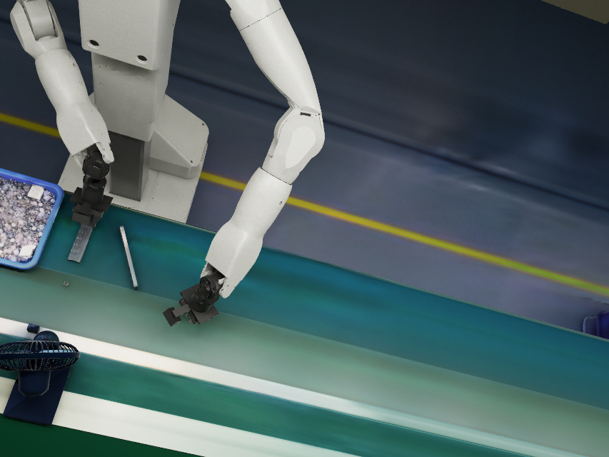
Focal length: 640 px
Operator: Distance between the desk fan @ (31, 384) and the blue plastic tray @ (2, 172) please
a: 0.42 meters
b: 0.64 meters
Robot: b
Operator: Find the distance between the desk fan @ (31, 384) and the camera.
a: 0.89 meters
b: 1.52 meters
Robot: b
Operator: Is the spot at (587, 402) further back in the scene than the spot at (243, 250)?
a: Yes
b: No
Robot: a
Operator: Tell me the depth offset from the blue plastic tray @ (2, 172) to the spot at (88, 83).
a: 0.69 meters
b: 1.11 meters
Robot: b
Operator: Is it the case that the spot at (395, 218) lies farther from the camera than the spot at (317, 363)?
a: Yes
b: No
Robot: a
